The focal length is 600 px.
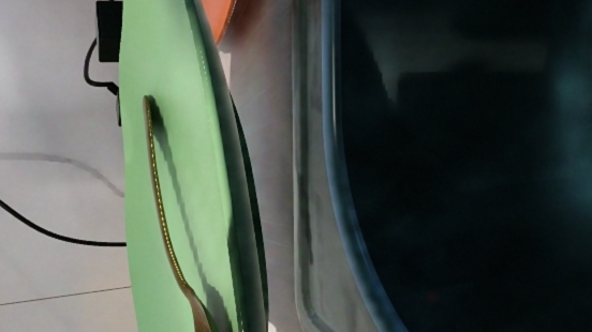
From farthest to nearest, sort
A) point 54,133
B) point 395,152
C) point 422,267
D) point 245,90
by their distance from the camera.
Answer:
point 54,133
point 245,90
point 395,152
point 422,267

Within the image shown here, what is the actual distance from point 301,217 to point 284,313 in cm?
8.2

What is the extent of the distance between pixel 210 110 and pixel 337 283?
0.184 meters

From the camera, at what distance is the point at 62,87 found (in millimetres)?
964

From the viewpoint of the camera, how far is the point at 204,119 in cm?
21.8

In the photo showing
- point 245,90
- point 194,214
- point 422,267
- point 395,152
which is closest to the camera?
point 194,214

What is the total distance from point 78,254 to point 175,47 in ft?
2.778

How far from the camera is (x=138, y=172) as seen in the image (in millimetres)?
325

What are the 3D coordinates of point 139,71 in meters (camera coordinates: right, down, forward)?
(-0.079, -0.048, 0.302)

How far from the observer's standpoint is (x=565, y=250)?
308 millimetres

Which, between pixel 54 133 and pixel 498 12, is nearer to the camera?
pixel 498 12

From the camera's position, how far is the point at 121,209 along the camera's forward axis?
102.8 centimetres

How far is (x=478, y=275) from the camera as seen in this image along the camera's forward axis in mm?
291

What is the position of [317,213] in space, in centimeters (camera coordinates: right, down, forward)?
(1.2, 2.6, 32.8)

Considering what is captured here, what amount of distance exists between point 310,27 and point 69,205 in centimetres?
79.0

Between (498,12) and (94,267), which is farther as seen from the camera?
(94,267)

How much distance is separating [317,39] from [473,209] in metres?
0.120

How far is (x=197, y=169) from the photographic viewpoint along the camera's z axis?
235 millimetres

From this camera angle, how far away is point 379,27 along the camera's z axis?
0.306m

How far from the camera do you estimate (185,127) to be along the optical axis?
0.250 metres

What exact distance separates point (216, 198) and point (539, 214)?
0.629 feet

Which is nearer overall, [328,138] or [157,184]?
[157,184]

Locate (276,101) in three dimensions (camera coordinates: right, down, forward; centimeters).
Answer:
(-1.3, -4.1, 37.9)
